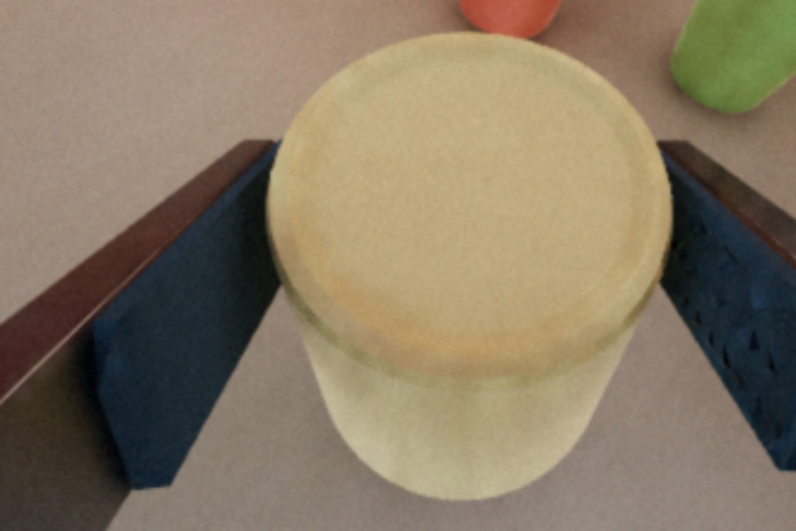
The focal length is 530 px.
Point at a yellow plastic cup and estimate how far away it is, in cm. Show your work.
Position in the image: (510, 240)
Edge pixels: (272, 165), (626, 342)
Size in pixels = √((626 − 272)² + (342 − 165)²) = 396 px
Actual size ≈ 4.9 cm
Distance = focal length × actual size / size in pixels = 530 × 4.9 / 396 = 6.6 cm
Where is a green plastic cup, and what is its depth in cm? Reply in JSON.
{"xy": [732, 63], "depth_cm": 25.5}
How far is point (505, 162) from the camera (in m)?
0.071
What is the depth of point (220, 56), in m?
0.243
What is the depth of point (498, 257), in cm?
6.5
